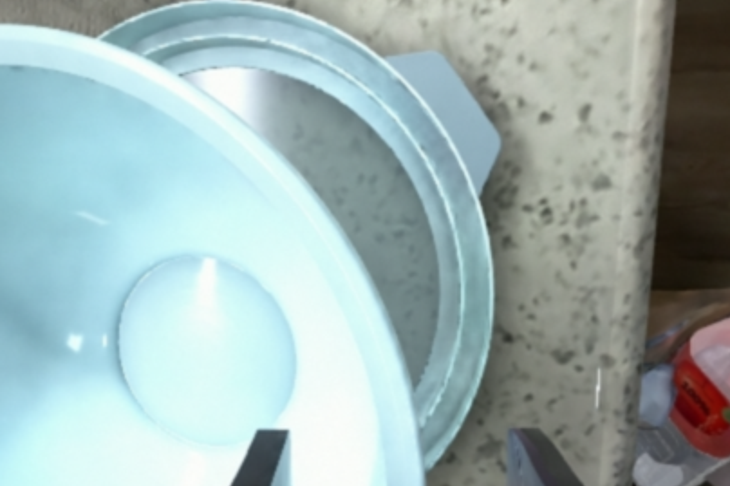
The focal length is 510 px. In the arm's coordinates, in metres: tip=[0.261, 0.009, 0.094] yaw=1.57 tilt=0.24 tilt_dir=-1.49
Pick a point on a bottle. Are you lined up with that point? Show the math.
Bottle: at (718, 371)
Spot straight below the gripper: (430, 381)
Offset right in the picture ≈ 0.206 m
Offset up in the picture ≈ -0.083 m
Picture right, in the arm's axes = (cos(yaw), sin(yaw)) = (cos(1.57), sin(1.57)) = (0.001, 1.000)
Picture up, in the arm's axes = (-sin(yaw), cos(yaw)) = (-1.000, 0.001)
Move = offset right × picture right + offset up × picture up = 0.206 × (0.001, 1.000) + (-0.083) × (-1.000, 0.001) = (0.083, 0.206) m
Goal = tip + move = (0.261, 0.009) + (0.083, 0.206) = (0.344, 0.215) m
Length of the move = √(0.083² + 0.206²) = 0.222 m
Lined up (within 0.02 m)? 0.222 ≥ 0.02, so no
